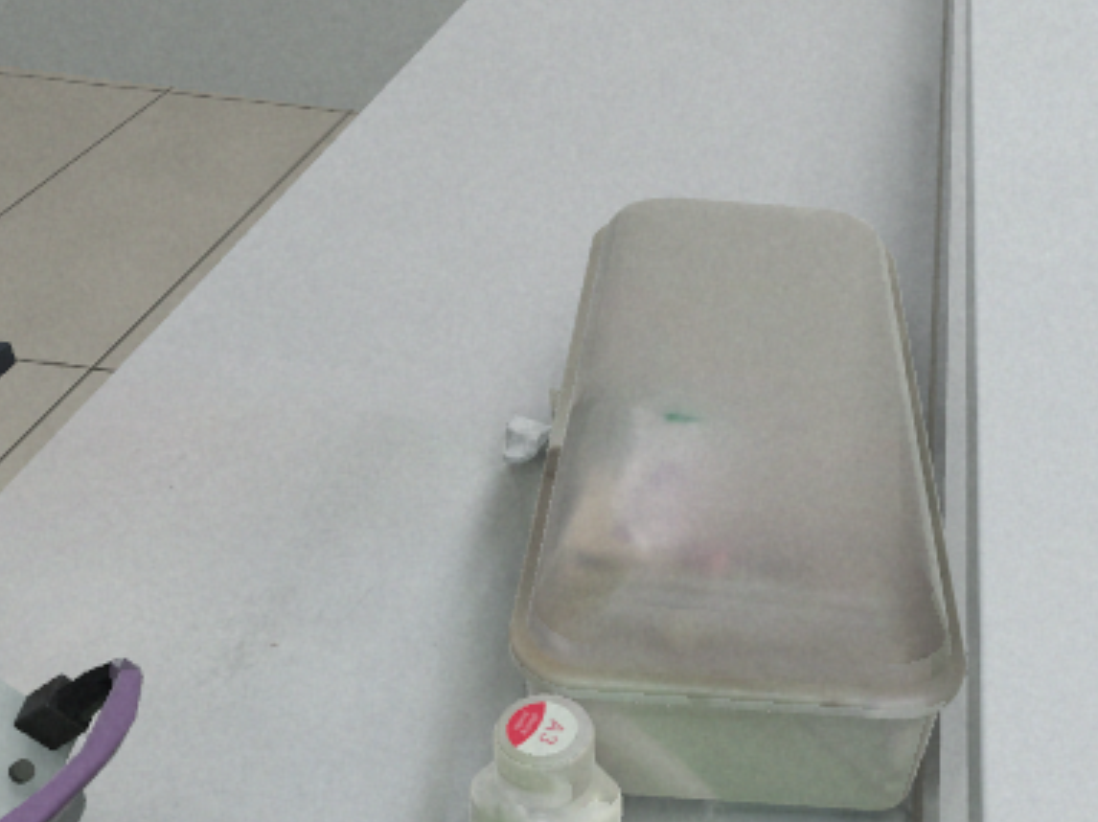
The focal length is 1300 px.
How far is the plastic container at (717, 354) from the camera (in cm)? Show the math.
Real size ≈ 14.7 cm
Opposite edges: (537, 488), (939, 514)
Size in the image = √((939 − 537)² + (514 − 488)²) = 403 px
Distance from the camera = focal length × real size ÷ size in the image = 1300 × 14.7 ÷ 403 = 47.4 cm
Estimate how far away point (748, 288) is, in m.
0.555
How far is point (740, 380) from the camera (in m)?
0.498
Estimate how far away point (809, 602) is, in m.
0.412
